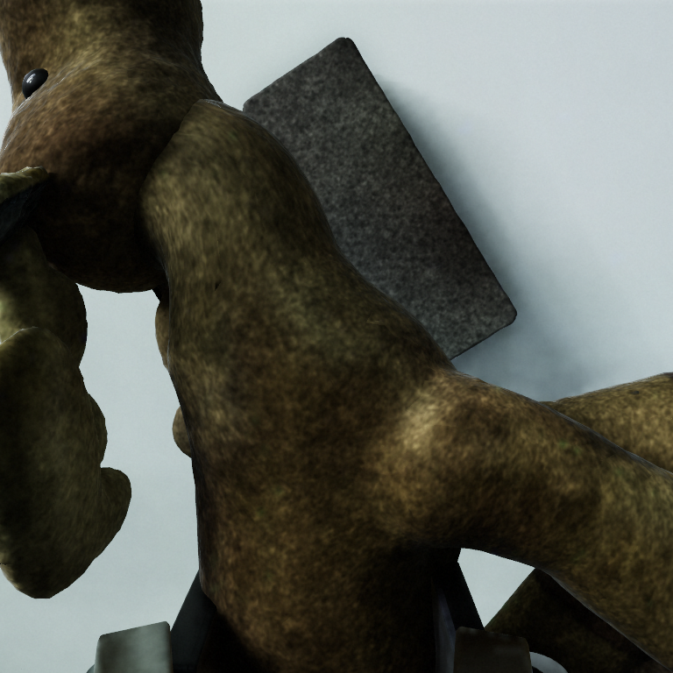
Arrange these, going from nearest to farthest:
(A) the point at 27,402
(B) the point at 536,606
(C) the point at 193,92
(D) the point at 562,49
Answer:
(A) the point at 27,402 < (C) the point at 193,92 < (B) the point at 536,606 < (D) the point at 562,49

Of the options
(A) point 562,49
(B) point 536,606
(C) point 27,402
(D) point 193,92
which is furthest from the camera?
(A) point 562,49

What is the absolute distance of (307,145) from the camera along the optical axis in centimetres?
24.4

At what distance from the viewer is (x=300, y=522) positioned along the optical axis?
0.112 m

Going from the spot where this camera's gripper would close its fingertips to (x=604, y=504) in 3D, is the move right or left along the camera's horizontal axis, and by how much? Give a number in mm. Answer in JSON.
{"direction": "right", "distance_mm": 46}

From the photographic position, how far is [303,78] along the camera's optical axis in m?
0.241

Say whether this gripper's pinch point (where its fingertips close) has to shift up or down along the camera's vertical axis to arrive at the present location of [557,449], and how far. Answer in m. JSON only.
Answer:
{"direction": "up", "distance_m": 0.039}

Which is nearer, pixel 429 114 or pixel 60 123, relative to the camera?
pixel 60 123

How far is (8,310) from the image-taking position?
0.357 ft

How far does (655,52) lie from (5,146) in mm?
255

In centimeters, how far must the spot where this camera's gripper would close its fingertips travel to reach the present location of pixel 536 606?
4.9

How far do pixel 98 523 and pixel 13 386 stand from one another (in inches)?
1.55

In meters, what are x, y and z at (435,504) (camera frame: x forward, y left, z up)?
(0.105, -0.016, -0.027)

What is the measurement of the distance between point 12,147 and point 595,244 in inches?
9.17

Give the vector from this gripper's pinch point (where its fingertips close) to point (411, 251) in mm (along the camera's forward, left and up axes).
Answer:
(104, -30, 91)

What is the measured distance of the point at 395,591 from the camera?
0.120 m

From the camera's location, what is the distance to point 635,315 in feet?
0.917

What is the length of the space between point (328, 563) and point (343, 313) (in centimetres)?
4.4

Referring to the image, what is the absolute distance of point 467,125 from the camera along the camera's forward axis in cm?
27.2

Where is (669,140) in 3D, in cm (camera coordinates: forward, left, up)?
(27.0, -13.8, 8.1)

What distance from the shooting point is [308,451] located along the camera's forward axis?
0.358 ft

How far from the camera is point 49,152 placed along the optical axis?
11.0 cm

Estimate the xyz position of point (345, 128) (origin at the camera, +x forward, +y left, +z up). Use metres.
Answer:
(0.242, -0.003, 0.078)

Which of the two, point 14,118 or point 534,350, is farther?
point 534,350

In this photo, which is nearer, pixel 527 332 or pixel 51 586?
pixel 51 586

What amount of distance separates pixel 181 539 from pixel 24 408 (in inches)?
8.50

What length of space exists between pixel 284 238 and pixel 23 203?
0.042 metres
